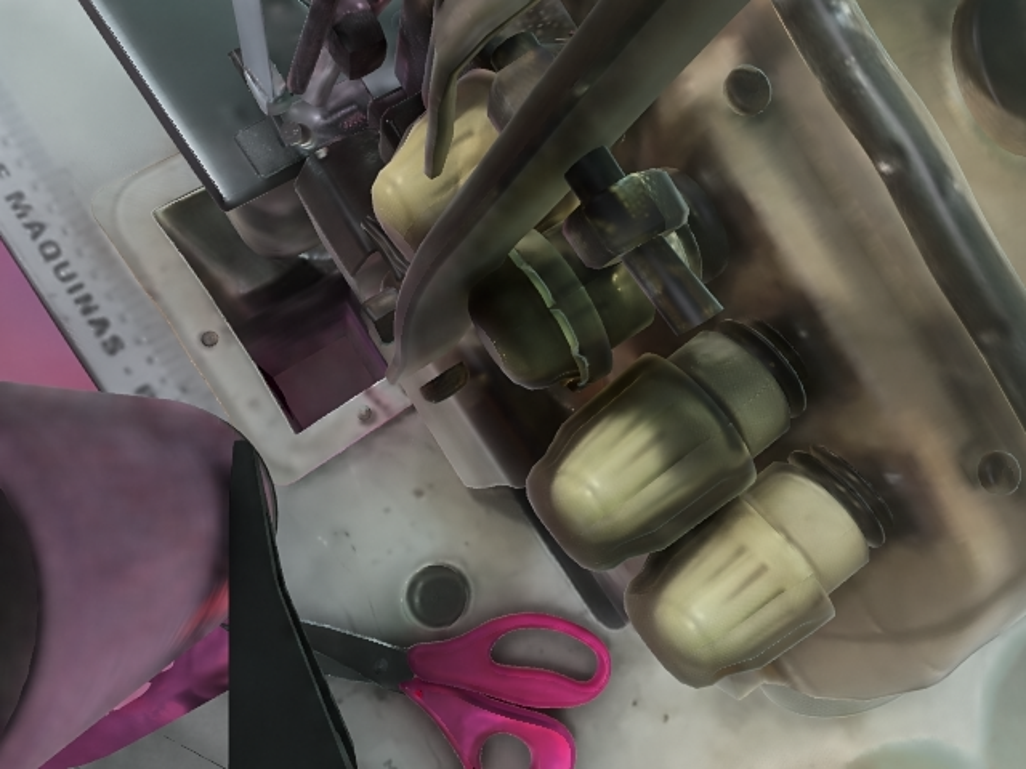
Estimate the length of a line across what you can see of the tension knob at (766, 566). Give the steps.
Physical span: about 4.3 cm
Endpoints: (651, 651), (844, 509)
Apparent span = sqrt((844 - 651)^2 + (651 - 509)^2) = 240 px
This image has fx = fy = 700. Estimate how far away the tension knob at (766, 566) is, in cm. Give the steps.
Distance = focal length * physical span / apparent span = 700 * 4.3 / 240 = 12.5 cm
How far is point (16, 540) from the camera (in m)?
0.068
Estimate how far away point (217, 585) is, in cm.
13.8
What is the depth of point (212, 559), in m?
0.130
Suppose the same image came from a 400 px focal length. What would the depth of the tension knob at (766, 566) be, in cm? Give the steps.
Distance = focal length * physical span / apparent span = 400 * 4.3 / 240 = 7.2 cm
